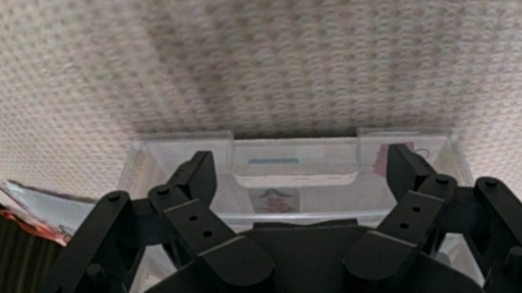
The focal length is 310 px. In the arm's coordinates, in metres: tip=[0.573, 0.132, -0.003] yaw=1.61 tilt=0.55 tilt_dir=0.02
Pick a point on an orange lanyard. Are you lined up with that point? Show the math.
Orange lanyard: at (64, 229)
Where the gripper would land: (299, 109)
Error right in the image ≈ -0.329 m
Error up in the image ≈ -0.210 m
Image right, in the arm's axes = (cos(yaw), sin(yaw)) = (cos(1.61), sin(1.61)) = (-0.039, 0.999)
Image up, in the arm's axes = (-sin(yaw), cos(yaw)) = (-0.999, -0.039)
Move = error right × image right + error up × image up = -0.329 × (-0.039, 0.999) + (-0.210) × (-0.999, -0.039) = (0.223, -0.320) m
Target = tip + move = (0.573, 0.132) + (0.223, -0.320) = (0.796, -0.188) m
Length of the move = √(0.223² + (-0.320)²) = 0.390 m
Lined up (within 0.02 m)? 0.390 ≥ 0.02, so no
